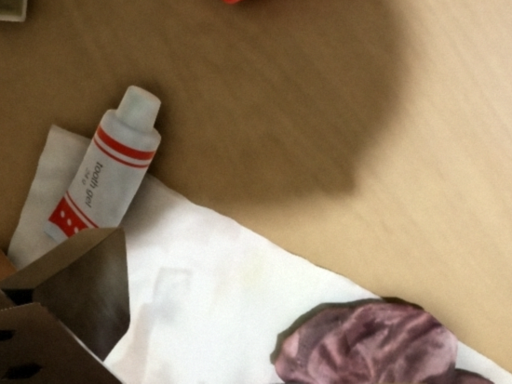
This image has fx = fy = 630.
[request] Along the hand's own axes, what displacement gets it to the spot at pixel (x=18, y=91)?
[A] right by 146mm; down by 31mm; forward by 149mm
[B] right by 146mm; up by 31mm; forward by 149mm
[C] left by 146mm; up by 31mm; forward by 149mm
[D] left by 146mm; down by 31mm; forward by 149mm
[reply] C
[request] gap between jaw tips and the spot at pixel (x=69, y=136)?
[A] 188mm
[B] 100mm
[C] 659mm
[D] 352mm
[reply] A
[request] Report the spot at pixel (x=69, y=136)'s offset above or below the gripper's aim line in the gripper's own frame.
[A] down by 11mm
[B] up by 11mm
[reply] B
